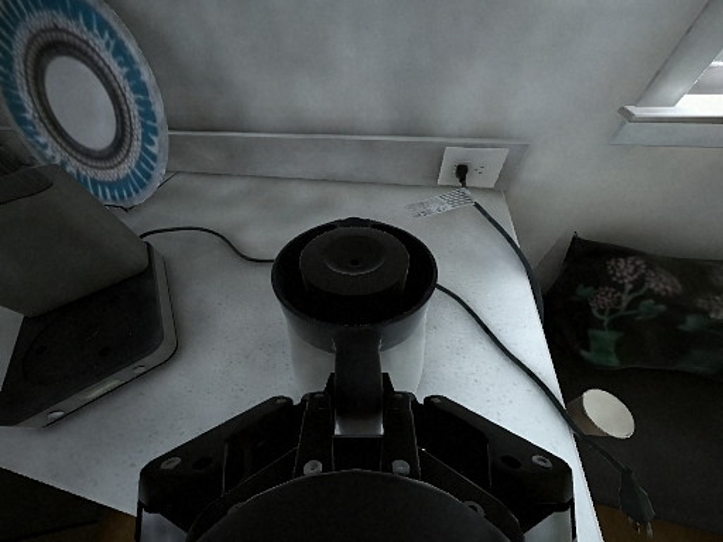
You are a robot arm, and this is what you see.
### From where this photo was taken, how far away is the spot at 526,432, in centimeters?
Roughly 26.0cm from the viewpoint.

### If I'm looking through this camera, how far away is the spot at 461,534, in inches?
I'd say 1.3in.

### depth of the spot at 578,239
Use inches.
Estimated at 23.3in.

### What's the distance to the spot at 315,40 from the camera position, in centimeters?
It's roughly 42.1cm from the lens.

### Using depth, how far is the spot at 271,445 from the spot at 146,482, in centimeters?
It's about 5.1cm.

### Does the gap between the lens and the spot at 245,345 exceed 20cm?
Yes.

